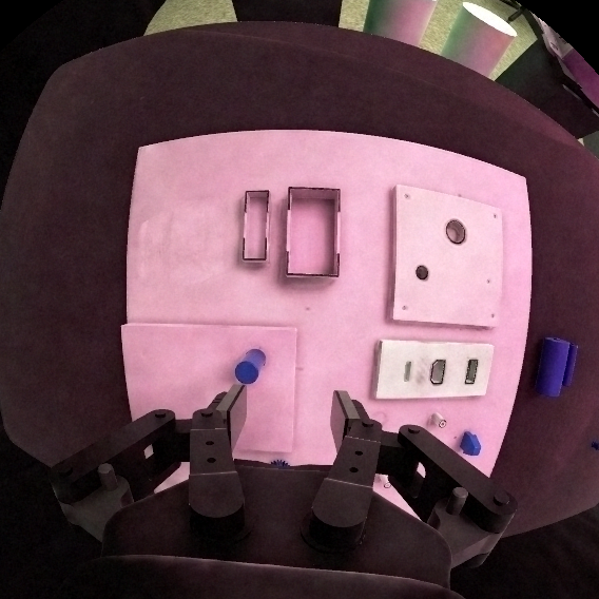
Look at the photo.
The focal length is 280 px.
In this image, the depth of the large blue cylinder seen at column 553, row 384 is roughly 19.6 cm.
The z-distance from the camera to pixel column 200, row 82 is 21.5 cm.
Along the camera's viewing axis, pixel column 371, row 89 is 21.5 cm out.
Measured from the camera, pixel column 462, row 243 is 20.6 cm away.
